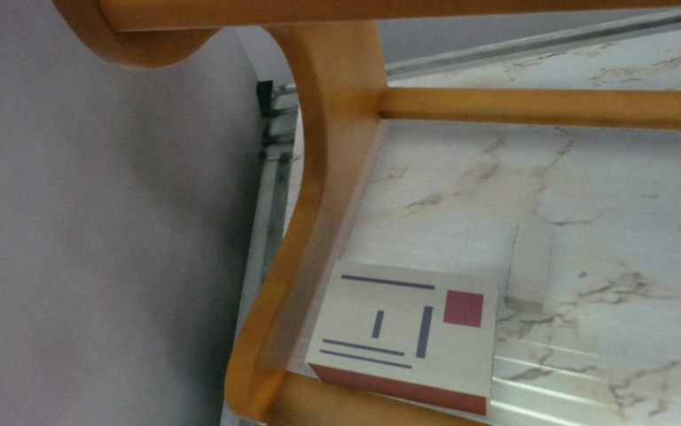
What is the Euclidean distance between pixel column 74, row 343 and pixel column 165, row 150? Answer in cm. 10.3 centimetres.
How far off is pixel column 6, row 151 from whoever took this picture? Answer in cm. 14.5 centimetres.
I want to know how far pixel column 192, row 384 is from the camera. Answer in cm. 22.9 centimetres.
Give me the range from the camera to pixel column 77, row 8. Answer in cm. 9.3 centimetres.
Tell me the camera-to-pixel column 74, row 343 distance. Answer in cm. 16.1 centimetres.
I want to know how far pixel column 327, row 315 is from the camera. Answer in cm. 17.2 centimetres.
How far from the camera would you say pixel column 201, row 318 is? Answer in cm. 24.4 centimetres.
